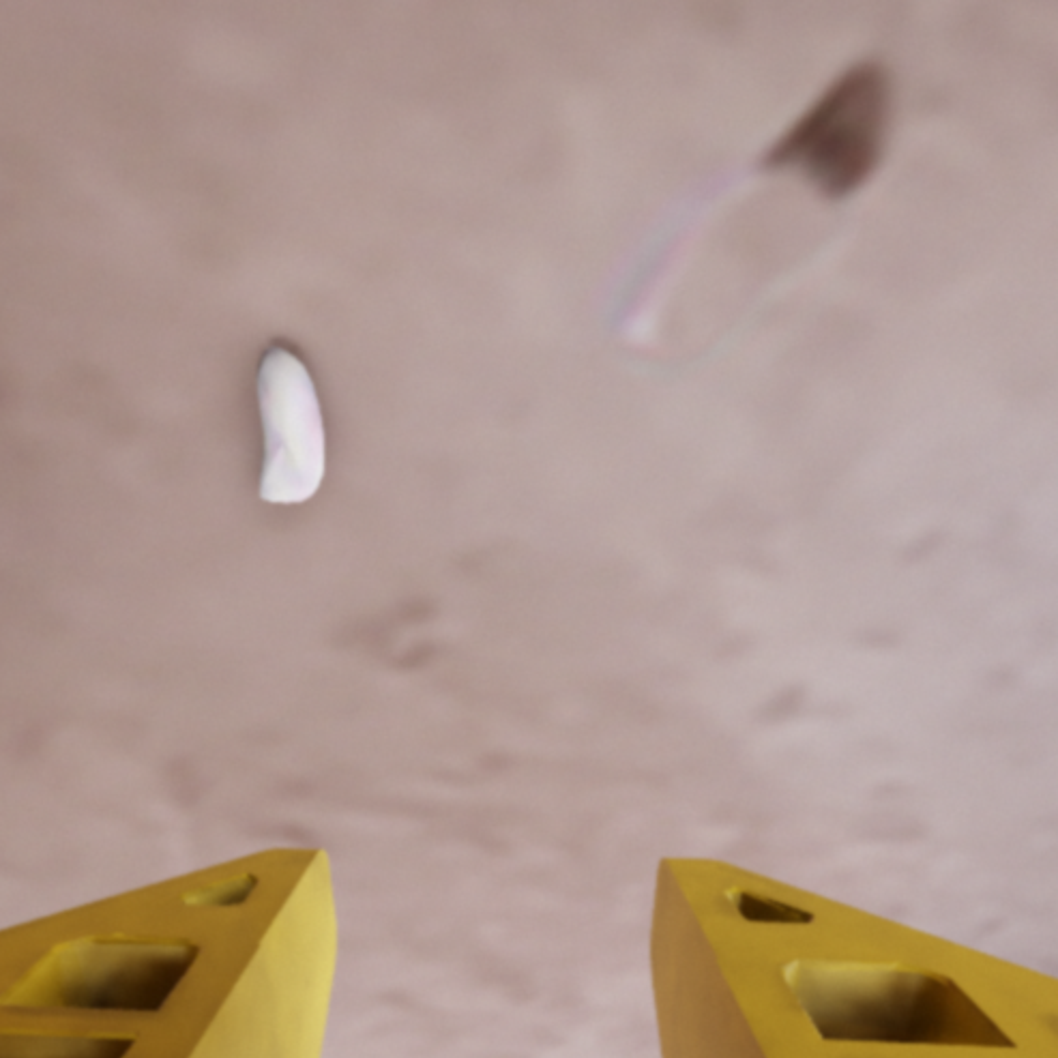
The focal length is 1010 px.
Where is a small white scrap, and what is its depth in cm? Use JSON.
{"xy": [292, 466], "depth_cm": 16.4}
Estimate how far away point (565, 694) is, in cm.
19.0
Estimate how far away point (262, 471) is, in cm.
16.6
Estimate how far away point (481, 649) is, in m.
0.186
